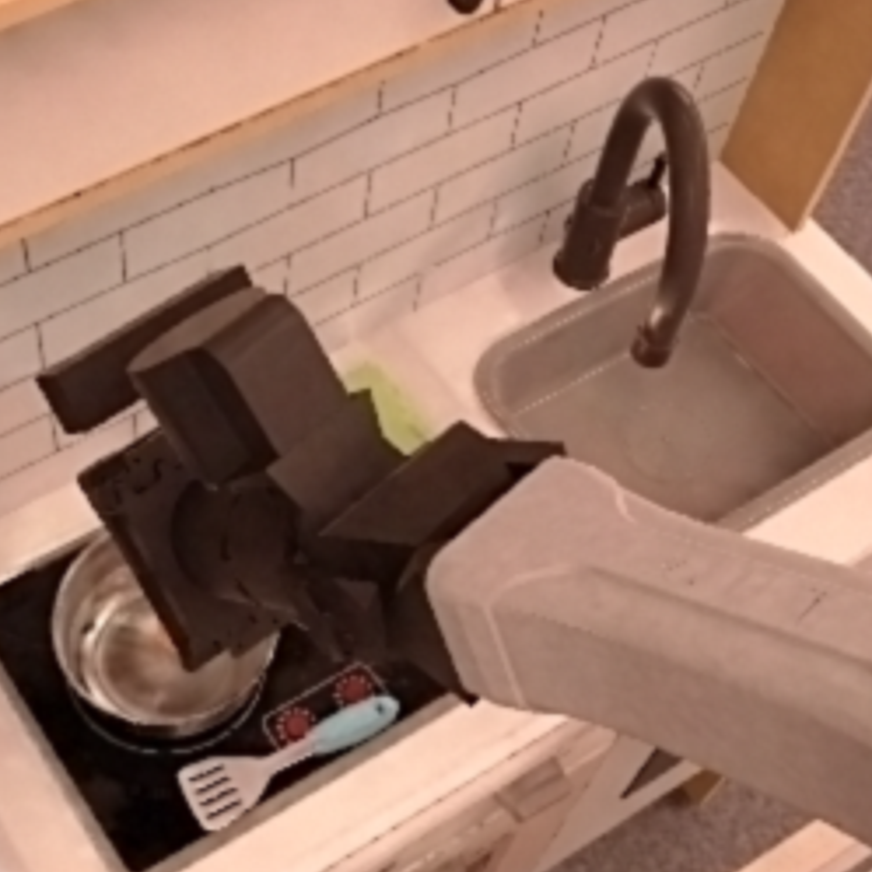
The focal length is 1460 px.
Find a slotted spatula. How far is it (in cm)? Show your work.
Position in the image: (334, 733)
Endpoints: (189, 803), (395, 700)
Span in pixels = √((395 - 189)² + (803 - 700)²) = 230 px
Physical span ≈ 12.3 cm
Distance = focal length × physical span / span in pixels = 1460 × 12.3 / 230 = 78.1 cm
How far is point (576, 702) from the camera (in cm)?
42.1
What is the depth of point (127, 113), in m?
0.544
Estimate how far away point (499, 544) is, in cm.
42.2
